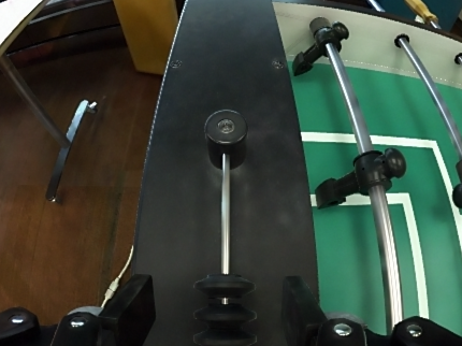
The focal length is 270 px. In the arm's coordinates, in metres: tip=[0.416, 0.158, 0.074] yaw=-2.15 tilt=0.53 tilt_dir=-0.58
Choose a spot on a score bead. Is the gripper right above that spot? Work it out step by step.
Score bead: at (228, 288)
Where the gripper would land: (219, 295)
Error right in the picture: about 0.004 m
Error up in the picture: about 0.004 m
Picture right, in the arm's axes = (cos(yaw), sin(yaw)) = (cos(-2.15), sin(-2.15)) = (-0.547, -0.837)
Picture up, in the arm's axes = (-sin(yaw), cos(yaw)) = (0.837, -0.547)
Move = error right * picture right + error up * picture up = 0.004 * (-0.547, -0.837) + 0.004 * (0.837, -0.547) = (0.001, -0.006) m
Target = tip + move = (0.416, 0.158) + (0.001, -0.006) = (0.417, 0.152) m
Distance to move = sqrt(0.001^2 + (-0.006)^2) = 0.006 m
Lined up (within 0.02 m)? 0.006 < 0.02, so yes
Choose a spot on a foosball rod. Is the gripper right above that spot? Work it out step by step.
Foosball rod: at (369, 166)
Where the gripper would land: (219, 295)
Error right in the picture: about 0.126 m
Error up in the picture: about 0.104 m
Picture right, in the arm's axes = (cos(yaw), sin(yaw)) = (cos(-2.15), sin(-2.15)) = (-0.547, -0.837)
Picture up, in the arm's axes = (-sin(yaw), cos(yaw)) = (0.837, -0.547)
Move = error right * picture right + error up * picture up = 0.126 * (-0.547, -0.837) + 0.104 * (0.837, -0.547) = (0.018, -0.162) m
Target = tip + move = (0.416, 0.158) + (0.018, -0.162) = (0.434, -0.004) m
Distance to move = sqrt(0.018^2 + (-0.162)^2) = 0.163 m
Lined up (within 0.02 m)? 0.163 >= 0.02, so no
